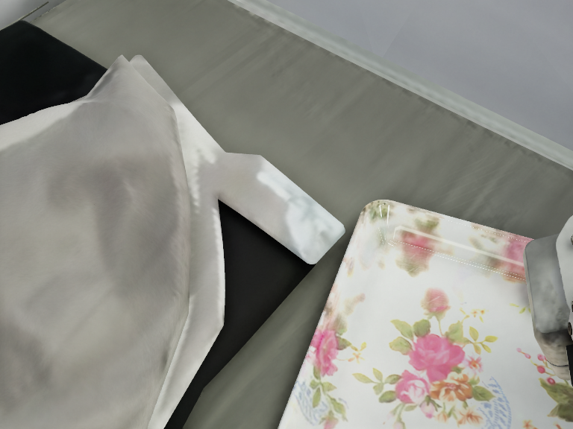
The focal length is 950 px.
1. Tell me how far into the scene the surface at (186,206) sits, measured from the camera. Roughly is fine.
18 inches.
2. Which of these is closer to the viewer: the surface at (210,89) or the surface at (181,194)?
The surface at (181,194).
3. How far does the surface at (305,103) lie from the point of view of this shot? Roughly is fine.
22 inches.
4. Out of the surface at (3,246) and the surface at (466,254), which is closer in?
The surface at (3,246).
